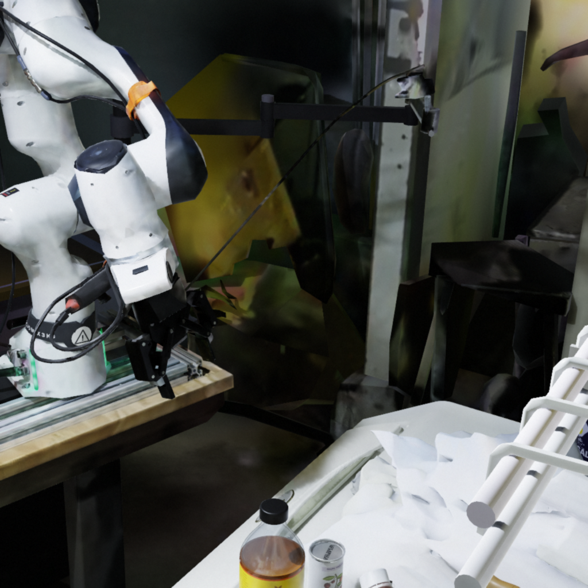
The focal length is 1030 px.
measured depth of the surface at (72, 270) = 1.75 m
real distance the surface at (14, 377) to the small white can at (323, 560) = 0.92 m
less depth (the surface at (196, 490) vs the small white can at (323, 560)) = The small white can at (323, 560)
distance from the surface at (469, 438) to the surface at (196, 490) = 1.85 m
